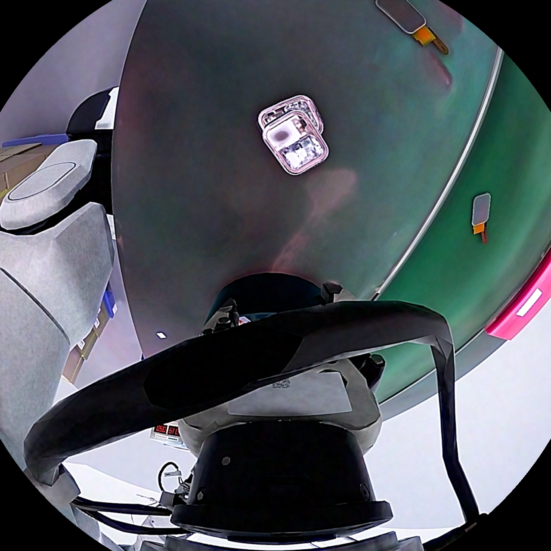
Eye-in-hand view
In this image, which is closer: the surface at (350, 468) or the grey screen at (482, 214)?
The surface at (350, 468).
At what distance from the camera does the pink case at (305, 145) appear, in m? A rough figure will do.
About 0.15m.
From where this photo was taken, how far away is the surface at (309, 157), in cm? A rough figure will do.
About 15cm.
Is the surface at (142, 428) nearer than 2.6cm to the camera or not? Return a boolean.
True
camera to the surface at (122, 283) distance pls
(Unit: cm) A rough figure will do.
About 135cm.
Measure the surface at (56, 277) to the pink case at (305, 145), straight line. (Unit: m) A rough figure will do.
About 0.28m.
